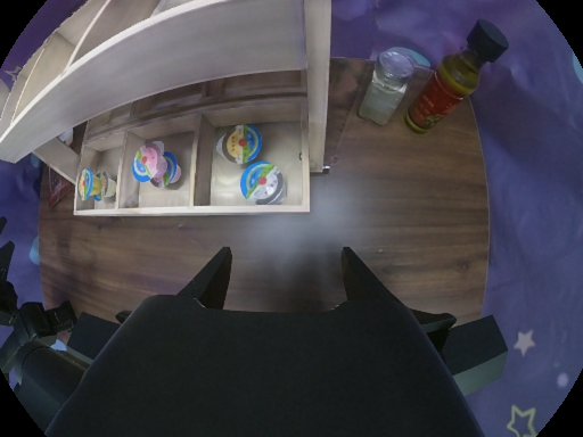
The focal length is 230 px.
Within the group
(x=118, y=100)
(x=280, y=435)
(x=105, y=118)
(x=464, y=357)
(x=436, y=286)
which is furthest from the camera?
(x=105, y=118)

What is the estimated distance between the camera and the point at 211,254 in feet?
0.94

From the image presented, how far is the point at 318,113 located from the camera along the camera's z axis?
0.17 metres

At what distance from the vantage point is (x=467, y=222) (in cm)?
25.8

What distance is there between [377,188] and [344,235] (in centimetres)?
7.4

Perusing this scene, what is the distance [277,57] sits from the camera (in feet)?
0.29

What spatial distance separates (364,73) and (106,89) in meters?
0.33

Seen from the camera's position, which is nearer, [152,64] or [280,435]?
[280,435]

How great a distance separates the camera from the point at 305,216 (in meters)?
0.28

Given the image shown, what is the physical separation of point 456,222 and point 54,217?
81.1 centimetres

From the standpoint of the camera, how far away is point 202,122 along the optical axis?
0.25 metres

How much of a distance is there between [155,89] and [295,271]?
0.24 m

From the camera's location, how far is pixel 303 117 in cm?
23.4

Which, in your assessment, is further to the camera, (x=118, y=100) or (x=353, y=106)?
(x=353, y=106)

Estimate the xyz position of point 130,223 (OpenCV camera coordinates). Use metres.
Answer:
(-0.261, 0.008, 0.302)

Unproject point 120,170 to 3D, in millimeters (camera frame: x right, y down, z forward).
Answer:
(-246, -70, 255)

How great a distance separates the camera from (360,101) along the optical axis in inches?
11.03
